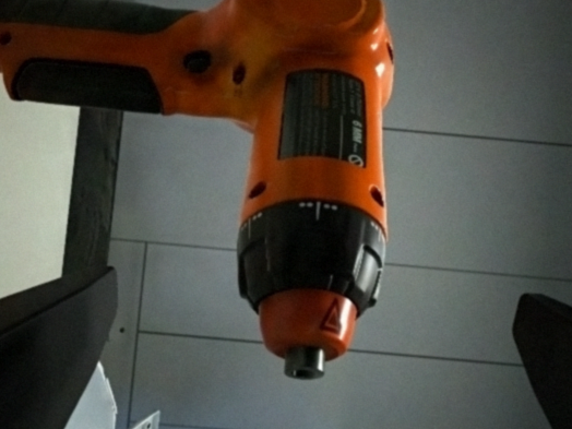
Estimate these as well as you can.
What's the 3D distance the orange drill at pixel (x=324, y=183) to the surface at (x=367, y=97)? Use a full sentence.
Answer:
The orange drill at pixel (x=324, y=183) and the surface at (x=367, y=97) are 4.9 cm apart.
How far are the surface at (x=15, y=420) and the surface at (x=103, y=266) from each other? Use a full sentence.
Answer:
The segment joining the surface at (x=15, y=420) and the surface at (x=103, y=266) has a length of 3.5 cm.
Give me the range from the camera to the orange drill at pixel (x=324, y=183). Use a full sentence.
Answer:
The scene depth at the orange drill at pixel (x=324, y=183) is 16.0 cm.
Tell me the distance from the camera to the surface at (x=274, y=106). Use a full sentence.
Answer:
The surface at (x=274, y=106) has a depth from the camera of 18.8 cm.
